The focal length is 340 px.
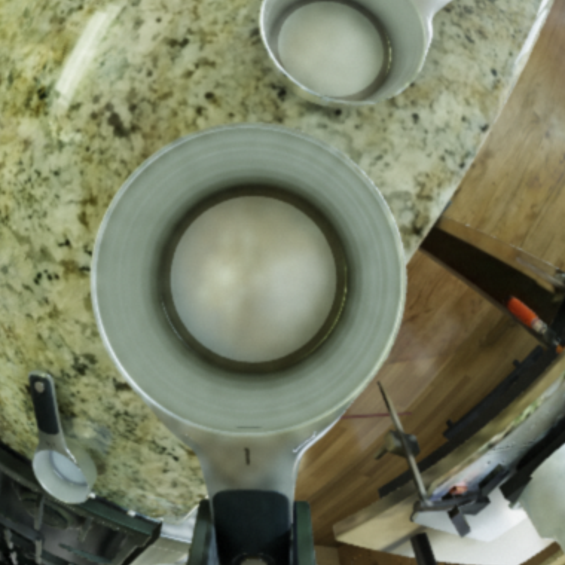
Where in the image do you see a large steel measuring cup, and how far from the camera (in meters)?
[235, 299], 0.129 meters

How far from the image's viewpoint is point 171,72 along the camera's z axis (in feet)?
0.46

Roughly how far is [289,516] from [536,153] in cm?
151.1

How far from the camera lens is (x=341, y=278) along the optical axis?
0.13m

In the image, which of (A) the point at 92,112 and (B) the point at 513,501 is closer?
(A) the point at 92,112

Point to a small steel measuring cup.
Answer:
(57, 476)

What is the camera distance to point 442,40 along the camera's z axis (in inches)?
5.44

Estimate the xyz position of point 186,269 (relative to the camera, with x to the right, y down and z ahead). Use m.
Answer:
(-0.038, -0.005, 0.128)

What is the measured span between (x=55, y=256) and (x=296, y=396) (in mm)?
167

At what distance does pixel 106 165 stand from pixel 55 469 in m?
0.28

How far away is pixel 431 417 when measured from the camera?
1488 millimetres

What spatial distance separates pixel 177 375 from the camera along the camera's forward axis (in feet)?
0.35

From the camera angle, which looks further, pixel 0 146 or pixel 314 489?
pixel 314 489

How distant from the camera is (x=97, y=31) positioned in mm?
126

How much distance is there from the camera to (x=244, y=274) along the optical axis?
129mm

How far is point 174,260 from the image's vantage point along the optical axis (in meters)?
0.13

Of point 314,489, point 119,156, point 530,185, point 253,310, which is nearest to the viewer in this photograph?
point 253,310

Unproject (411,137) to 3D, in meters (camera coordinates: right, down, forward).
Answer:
(0.069, -0.077, 0.160)

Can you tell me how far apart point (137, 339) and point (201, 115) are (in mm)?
114
